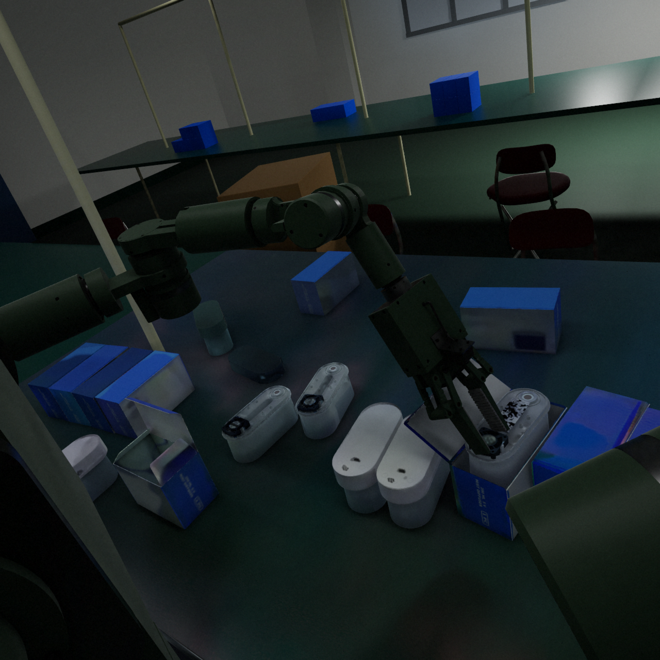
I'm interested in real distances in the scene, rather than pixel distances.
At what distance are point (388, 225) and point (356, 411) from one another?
4.278 ft

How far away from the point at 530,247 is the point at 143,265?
141.7 cm

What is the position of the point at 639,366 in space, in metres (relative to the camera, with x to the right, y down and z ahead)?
(0.545, 0.064, 0.930)

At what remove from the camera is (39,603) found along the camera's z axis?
246 mm

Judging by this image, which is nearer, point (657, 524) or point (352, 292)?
point (657, 524)

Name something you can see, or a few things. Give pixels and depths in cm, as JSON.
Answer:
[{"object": "folding carton", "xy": [517, 316], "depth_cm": 100.6}]

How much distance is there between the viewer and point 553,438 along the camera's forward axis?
70.4cm

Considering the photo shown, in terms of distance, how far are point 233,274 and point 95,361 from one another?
2.146ft

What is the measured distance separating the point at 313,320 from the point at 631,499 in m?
1.261

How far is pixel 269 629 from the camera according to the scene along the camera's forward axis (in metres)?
0.682

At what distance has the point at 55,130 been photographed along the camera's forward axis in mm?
1099

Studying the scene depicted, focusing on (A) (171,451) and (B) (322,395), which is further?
(B) (322,395)

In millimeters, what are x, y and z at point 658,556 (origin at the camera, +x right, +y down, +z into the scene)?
(69, 48, 111)

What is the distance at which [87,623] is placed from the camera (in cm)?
27.5

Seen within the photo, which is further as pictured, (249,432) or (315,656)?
(249,432)

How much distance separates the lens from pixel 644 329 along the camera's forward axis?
101.2 cm

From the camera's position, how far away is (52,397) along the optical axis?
1211 mm

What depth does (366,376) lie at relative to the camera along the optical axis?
1.105 m
